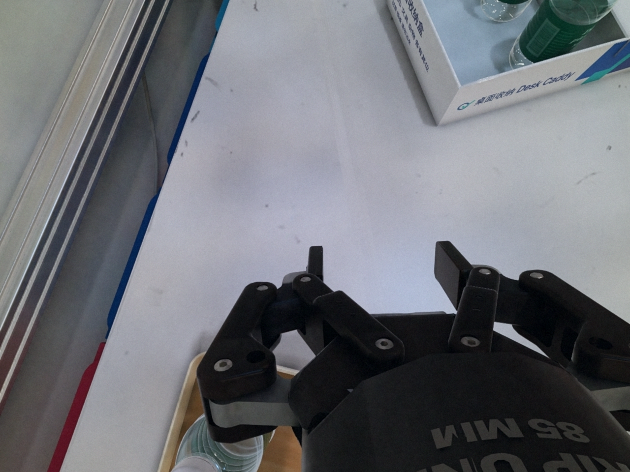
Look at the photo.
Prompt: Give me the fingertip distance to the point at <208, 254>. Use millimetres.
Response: 286 millimetres

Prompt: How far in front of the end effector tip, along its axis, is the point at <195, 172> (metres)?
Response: 0.271 metres

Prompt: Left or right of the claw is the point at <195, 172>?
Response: left

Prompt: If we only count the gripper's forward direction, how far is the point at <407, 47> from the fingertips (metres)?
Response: 0.355 metres

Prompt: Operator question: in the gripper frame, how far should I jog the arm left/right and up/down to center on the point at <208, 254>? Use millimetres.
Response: 167 millimetres to the left, 94 millimetres down

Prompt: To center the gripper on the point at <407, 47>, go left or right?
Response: right

